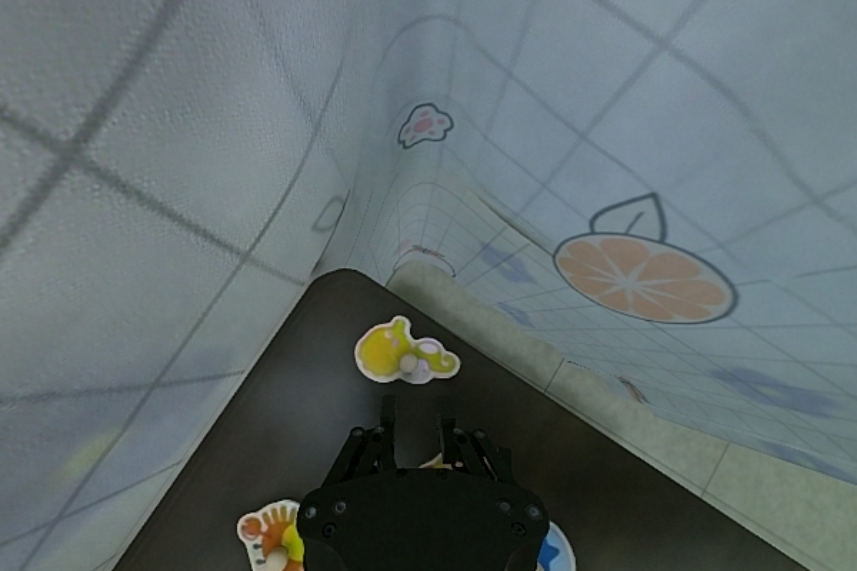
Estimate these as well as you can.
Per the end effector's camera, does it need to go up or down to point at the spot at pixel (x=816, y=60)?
Up
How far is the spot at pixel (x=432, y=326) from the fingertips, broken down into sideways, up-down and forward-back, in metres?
Right 0.012 meters, up 0.028 meters, forward 0.053 meters
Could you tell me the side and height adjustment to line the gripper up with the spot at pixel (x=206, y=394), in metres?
Left 0.123 meters, up 0.006 meters
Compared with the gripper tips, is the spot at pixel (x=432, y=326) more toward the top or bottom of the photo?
Top
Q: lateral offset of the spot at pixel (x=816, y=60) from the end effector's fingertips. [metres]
Right 0.174 meters
